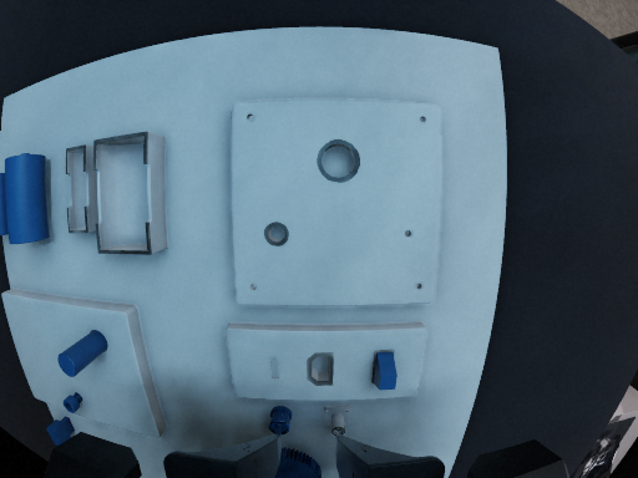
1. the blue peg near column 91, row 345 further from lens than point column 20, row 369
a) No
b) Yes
a) No
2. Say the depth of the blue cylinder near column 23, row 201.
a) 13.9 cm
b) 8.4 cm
a) 13.9 cm
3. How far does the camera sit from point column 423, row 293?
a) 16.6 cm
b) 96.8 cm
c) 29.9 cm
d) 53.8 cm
a) 16.6 cm
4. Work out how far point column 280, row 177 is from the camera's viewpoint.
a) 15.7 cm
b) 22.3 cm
a) 15.7 cm
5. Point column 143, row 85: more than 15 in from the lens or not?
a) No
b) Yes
a) No
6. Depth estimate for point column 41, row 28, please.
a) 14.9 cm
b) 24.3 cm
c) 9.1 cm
a) 14.9 cm
